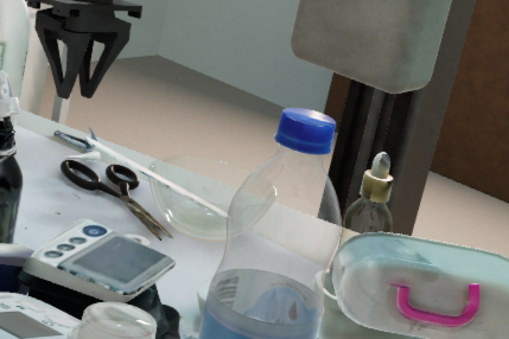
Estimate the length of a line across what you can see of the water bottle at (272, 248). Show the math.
True span ≈ 6.0 cm
Opposite edges: (226, 239), (329, 261)
Apparent span = sqrt((329 - 226)^2 + (261 - 239)^2) = 105 px
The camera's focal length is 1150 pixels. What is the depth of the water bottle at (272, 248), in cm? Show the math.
Depth = focal length * true span / apparent span = 1150 * 6.0 / 105 = 65.7 cm
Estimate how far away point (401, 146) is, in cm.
148.1
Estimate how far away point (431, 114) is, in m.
1.508
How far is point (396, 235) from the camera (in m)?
0.823
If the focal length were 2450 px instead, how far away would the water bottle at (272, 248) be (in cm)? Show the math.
Depth = focal length * true span / apparent span = 2450 * 6.0 / 105 = 140.0 cm
